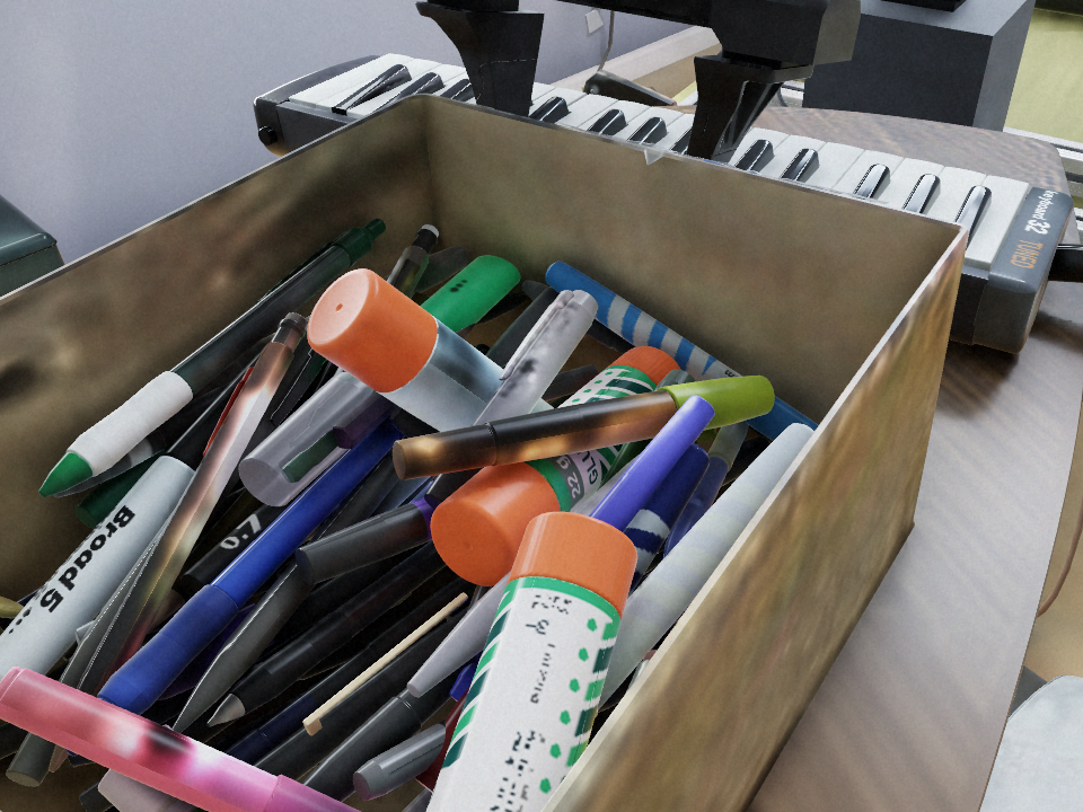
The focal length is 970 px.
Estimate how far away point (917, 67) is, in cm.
74.2
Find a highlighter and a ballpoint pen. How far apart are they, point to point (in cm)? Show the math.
Highlighter: pixel (433, 449), depth ≈ 23.4 cm
Ballpoint pen: pixel (167, 395), depth ≈ 26.4 cm
Offset in the image plane ≈ 8.0 cm
Depth offset = 26.4 − 23.4 = 3.0 cm
Total distance = √(offset in the image plane² + depth offset²) = √(8.0² + 3.0²) = 8.5 cm
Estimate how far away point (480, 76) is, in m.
0.41
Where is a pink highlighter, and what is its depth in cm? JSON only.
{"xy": [137, 734], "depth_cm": 18.7}
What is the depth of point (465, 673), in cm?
23.0
